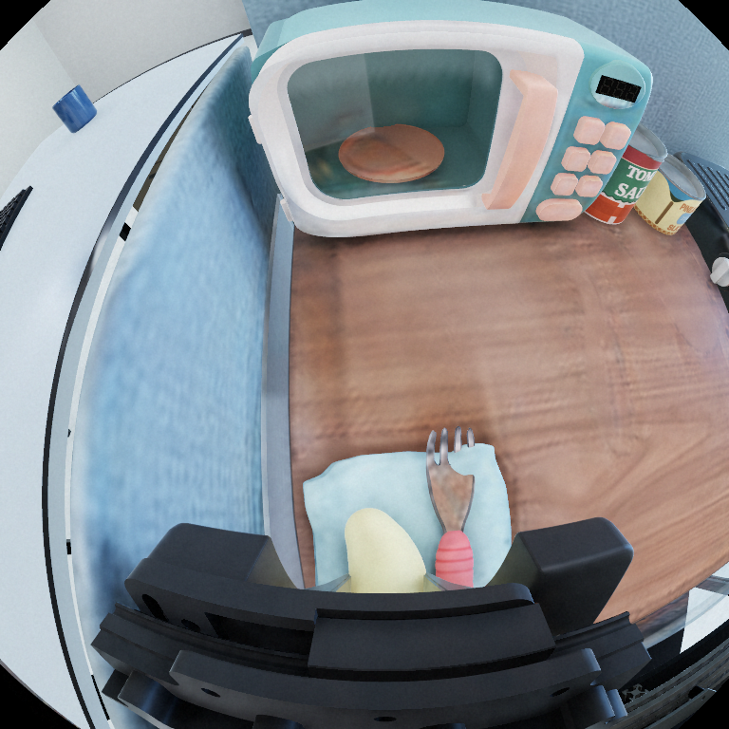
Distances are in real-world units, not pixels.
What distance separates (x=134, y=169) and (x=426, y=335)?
1.194 ft

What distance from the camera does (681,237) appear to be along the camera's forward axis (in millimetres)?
202

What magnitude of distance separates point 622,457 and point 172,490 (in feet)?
0.763

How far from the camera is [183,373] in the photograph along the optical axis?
109 mm

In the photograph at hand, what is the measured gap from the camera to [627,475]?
0.499 feet

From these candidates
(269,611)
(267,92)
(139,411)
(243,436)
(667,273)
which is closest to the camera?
(269,611)

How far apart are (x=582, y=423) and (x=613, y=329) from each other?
7.4 cm

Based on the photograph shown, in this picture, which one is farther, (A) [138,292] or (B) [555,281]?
(B) [555,281]

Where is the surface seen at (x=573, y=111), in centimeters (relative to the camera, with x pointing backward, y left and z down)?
(-11.3, -11.0, -13.3)

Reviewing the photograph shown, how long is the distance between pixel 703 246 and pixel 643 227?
0.085 metres

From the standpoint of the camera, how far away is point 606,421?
165mm

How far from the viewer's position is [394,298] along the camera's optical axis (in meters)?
0.205

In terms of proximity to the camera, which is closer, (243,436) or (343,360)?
(243,436)

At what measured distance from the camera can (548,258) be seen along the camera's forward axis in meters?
0.204

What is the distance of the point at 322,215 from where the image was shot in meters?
0.189

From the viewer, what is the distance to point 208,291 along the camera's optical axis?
134mm

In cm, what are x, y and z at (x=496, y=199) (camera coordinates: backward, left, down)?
(-17.0, -7.9, -9.8)
